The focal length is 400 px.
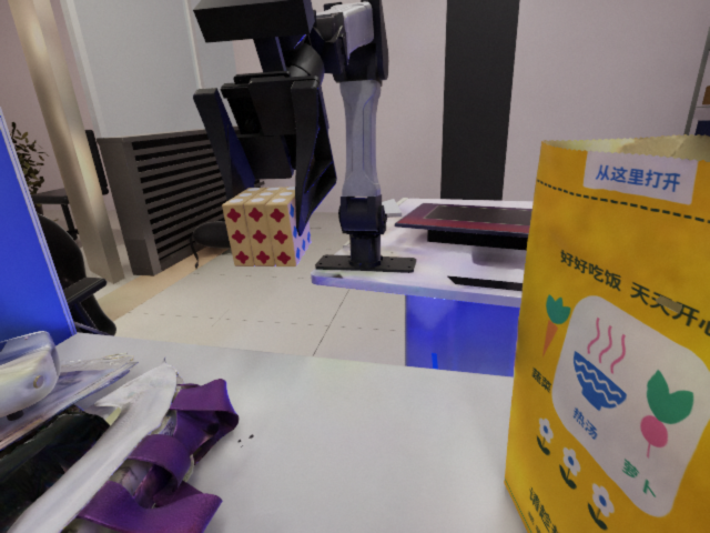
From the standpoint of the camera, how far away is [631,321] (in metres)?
0.199

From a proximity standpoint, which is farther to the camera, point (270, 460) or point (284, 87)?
point (270, 460)

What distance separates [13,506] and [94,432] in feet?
0.269

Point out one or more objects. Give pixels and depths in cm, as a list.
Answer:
- patterned cube (256, 215): 33.5 cm

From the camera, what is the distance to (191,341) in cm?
200.9

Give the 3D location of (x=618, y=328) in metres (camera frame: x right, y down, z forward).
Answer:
(0.135, 0.032, 0.206)

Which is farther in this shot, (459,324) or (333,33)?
(459,324)

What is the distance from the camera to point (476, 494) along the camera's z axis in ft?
1.094

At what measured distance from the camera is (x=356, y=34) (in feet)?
1.898

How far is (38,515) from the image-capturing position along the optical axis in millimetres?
262

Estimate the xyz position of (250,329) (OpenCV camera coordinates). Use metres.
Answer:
(-0.546, 0.326, 2.097)

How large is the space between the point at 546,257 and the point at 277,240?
8.12 inches

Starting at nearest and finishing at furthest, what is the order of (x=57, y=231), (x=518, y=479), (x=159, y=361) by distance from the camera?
(x=518, y=479) < (x=159, y=361) < (x=57, y=231)

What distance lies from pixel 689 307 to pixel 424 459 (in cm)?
26.6

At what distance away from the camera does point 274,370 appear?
19.97 inches

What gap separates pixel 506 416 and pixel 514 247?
0.521 metres

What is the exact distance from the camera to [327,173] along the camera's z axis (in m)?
0.393

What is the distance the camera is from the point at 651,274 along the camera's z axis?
0.186m
